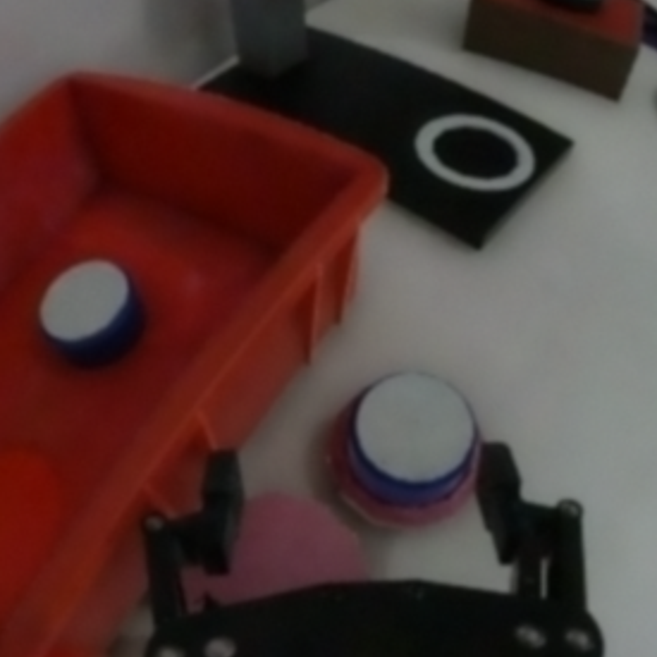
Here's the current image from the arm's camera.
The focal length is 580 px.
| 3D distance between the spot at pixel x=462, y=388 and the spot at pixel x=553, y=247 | 96 mm |
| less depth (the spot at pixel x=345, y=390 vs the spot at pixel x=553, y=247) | The spot at pixel x=345, y=390 |
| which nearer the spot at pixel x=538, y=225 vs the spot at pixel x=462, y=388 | The spot at pixel x=462, y=388 |
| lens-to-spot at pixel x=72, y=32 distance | 258 mm |
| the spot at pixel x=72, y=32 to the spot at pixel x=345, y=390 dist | 232 mm |
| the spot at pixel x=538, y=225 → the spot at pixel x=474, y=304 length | 65 mm |
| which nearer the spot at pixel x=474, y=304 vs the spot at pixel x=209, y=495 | The spot at pixel x=209, y=495 |
